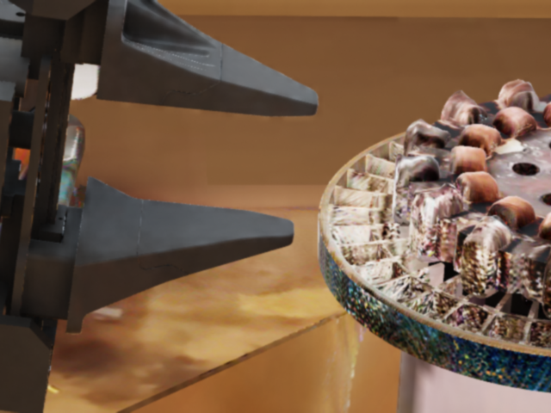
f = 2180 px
> Is distance camera to the spot at (455, 293) smaller than 20 inches? Answer in JSON.
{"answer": false}
> The spot at (248, 392) to the spot at (434, 397), how far (inches)? Answer in JSON.
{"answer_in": 3.8}
> distance camera the spot at (398, 288)
In inches, please. Answer in JSON.
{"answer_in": 26.8}
> I'd like the distance from the camera to the spot at (55, 33). In inches, please. Answer in JSON.
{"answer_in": 26.7}
> How long would a straight line from the spot at (55, 33) to the spot at (377, 351) be (inches)? Answer in JSON.
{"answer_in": 8.6}
